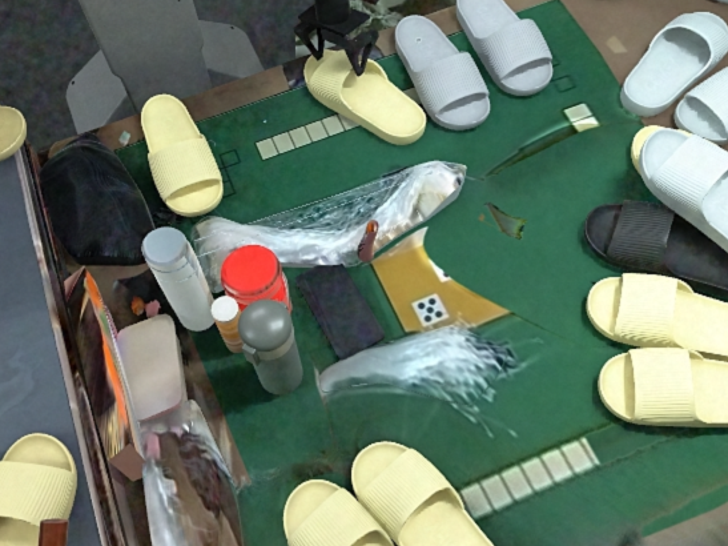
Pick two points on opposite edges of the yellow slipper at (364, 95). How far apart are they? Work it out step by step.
Actual span ≈ 10.6 cm
Edges: (351, 119), (381, 68)
Apparent span = √((381 − 351)² + (119 − 68)²) = 59 px
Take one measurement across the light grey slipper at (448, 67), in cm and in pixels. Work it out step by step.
Actual span ≈ 10.9 cm
Edges: (414, 85), (471, 57)
Apparent span = √((471 − 414)² + (85 − 57)²) = 64 px
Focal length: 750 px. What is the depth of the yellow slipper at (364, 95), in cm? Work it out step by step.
Depth = focal length × actual span / apparent span = 750 × 10.6 / 59 = 134.7 cm
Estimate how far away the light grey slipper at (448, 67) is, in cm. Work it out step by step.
Depth = focal length × actual span / apparent span = 750 × 10.9 / 64 = 127.7 cm
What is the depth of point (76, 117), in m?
1.833
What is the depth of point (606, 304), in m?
1.117
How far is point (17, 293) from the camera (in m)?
1.079
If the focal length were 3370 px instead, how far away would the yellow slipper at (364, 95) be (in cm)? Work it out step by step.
Depth = focal length × actual span / apparent span = 3370 × 10.6 / 59 = 605.5 cm
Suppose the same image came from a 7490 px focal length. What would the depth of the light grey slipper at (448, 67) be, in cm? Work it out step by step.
Depth = focal length × actual span / apparent span = 7490 × 10.9 / 64 = 1275.6 cm
